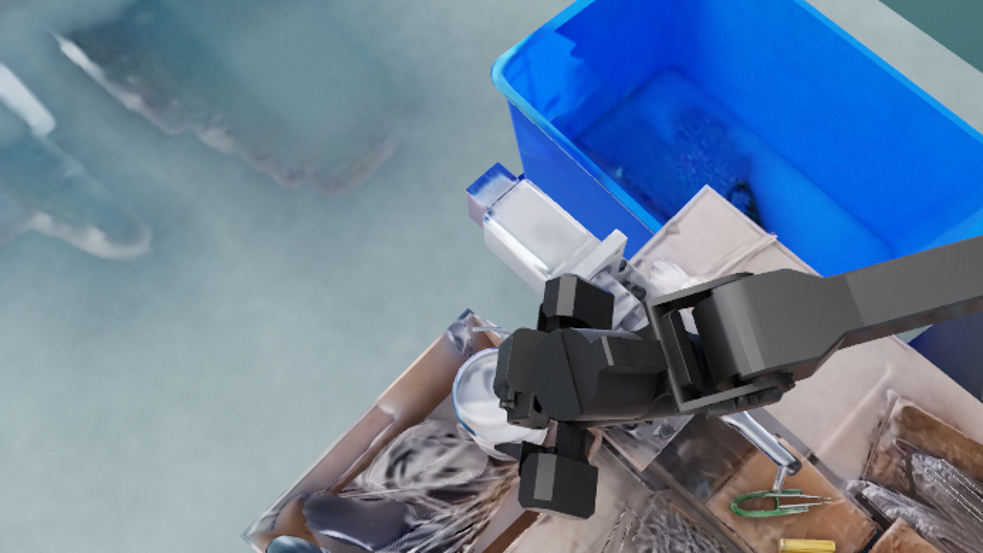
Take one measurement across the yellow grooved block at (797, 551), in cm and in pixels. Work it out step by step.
True span ~ 5.0 cm
Opposite edges: (778, 551), (833, 551)
Apparent span = 833 - 778 = 55 px
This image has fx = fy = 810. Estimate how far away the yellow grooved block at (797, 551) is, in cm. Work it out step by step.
Depth = focal length * true span / apparent span = 810 * 5.0 / 55 = 73.6 cm
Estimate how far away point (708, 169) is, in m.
1.412
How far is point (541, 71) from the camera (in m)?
1.224
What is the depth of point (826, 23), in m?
1.176
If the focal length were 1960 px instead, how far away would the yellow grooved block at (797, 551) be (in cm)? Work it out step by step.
Depth = focal length * true span / apparent span = 1960 * 5.0 / 55 = 178.2 cm
